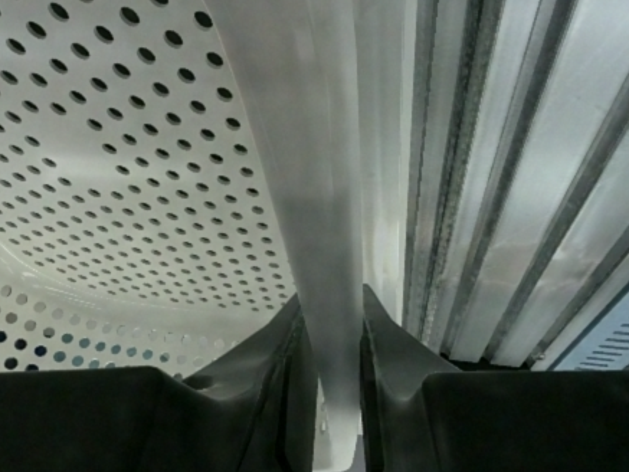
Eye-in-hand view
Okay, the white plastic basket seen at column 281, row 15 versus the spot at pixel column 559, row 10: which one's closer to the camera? white plastic basket seen at column 281, row 15
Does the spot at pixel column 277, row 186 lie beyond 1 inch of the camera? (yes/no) Yes.
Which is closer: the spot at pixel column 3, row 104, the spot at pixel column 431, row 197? spot at pixel column 3, row 104
